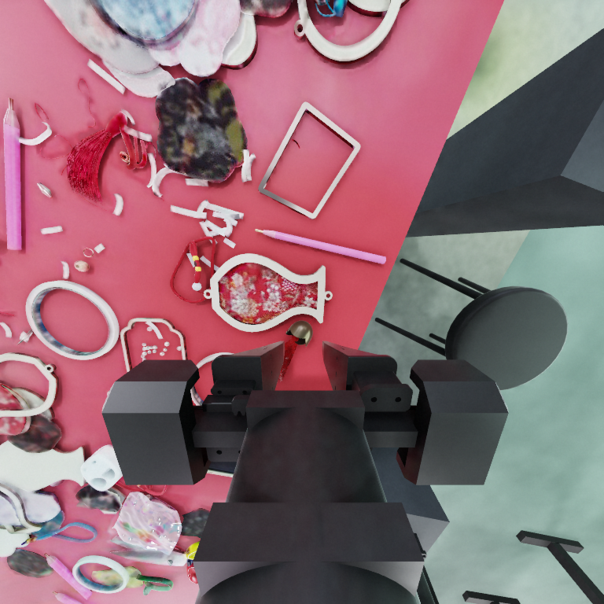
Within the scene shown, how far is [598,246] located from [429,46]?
1.458 m

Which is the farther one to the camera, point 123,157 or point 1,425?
point 1,425

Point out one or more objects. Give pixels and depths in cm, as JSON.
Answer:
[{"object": "vase shaped blank", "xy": [46, 464], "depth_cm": 27.4}, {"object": "pink stick", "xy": [9, 128], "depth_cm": 17.0}]

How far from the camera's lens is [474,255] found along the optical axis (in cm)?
92.3

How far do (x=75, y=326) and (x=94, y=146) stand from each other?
186mm

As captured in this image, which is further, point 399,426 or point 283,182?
point 283,182

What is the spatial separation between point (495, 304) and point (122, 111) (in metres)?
0.748

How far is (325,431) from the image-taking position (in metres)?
0.072

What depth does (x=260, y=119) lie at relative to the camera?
0.176 m

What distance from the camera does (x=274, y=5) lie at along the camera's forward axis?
0.501 feet

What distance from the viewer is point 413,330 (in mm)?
1022

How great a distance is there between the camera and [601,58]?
0.613 ft

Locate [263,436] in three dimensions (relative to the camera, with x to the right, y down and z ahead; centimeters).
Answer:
(-1.4, 4.9, 7.5)

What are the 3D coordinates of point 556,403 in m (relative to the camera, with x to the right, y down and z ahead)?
(1.460, 0.585, 1.161)

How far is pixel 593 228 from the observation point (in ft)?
2.942

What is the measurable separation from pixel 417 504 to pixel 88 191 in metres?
0.613

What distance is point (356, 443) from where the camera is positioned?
0.243 ft
